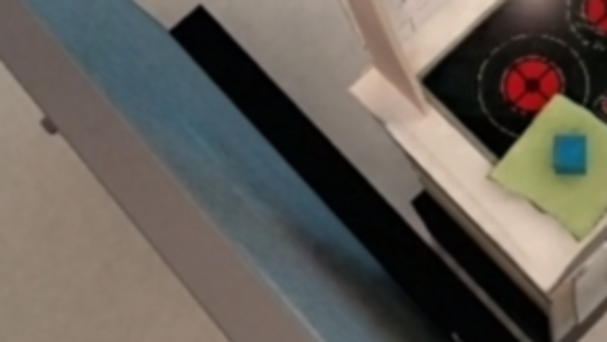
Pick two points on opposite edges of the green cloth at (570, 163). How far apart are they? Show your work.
Physical span ~ 10.3 cm
Endpoints: (536, 206), (604, 122)
Span in the image = sqrt((604 - 536)**2 + (206 - 122)**2) = 108 px
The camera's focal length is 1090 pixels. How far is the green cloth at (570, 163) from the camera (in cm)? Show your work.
Depth = focal length * physical span / span in the image = 1090 * 10.3 / 108 = 104.0 cm
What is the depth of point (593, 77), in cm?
106.5
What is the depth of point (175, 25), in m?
1.907
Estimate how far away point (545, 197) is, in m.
1.013
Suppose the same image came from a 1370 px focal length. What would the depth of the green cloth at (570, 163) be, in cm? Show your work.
Depth = focal length * physical span / span in the image = 1370 * 10.3 / 108 = 130.7 cm
